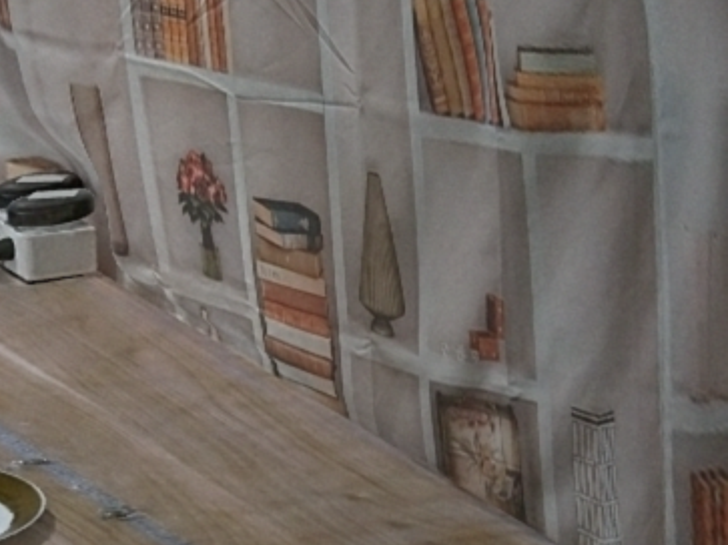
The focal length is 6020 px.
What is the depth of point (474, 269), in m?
4.835
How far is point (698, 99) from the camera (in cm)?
450.5
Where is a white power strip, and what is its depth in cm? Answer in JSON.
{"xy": [1, 249], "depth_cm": 555.9}
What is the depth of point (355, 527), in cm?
481.8
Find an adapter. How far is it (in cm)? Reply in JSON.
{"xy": [27, 211], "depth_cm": 554.1}
